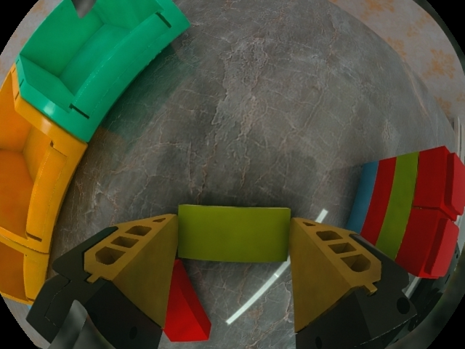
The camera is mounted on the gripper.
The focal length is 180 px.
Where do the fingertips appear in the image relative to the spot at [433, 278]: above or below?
above
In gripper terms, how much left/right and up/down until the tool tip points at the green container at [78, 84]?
17.5 cm left, 9.6 cm up
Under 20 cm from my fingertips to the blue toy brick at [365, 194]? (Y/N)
Y
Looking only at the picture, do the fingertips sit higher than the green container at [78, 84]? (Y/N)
N
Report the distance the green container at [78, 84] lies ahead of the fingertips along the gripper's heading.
7.8 cm
